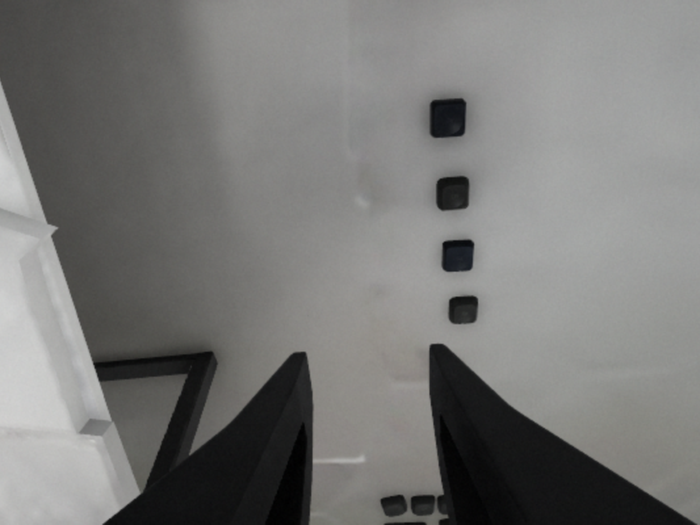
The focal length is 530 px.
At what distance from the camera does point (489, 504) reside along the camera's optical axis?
2.67 inches

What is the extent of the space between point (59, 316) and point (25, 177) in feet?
0.127

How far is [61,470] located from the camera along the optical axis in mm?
169

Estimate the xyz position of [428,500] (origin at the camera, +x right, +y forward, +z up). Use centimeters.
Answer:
(6.1, 40.9, -18.3)

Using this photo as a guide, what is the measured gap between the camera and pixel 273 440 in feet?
0.252

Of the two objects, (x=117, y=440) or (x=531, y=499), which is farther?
(x=117, y=440)

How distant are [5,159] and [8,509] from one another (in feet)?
0.416

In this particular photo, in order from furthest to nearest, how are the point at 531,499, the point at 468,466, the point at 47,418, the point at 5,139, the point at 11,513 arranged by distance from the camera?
the point at 11,513 → the point at 47,418 → the point at 5,139 → the point at 468,466 → the point at 531,499

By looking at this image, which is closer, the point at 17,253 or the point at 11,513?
the point at 17,253

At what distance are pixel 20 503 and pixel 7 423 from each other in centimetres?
3.8

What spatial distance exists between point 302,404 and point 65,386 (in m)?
0.087

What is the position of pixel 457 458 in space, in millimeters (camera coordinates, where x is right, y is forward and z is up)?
(20, 99, -37)

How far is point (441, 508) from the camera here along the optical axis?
0.411m

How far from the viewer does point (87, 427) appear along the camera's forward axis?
16.0 centimetres

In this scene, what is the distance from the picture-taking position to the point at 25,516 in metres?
0.182

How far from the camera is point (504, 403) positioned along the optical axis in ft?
0.261

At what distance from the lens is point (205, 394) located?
317 mm
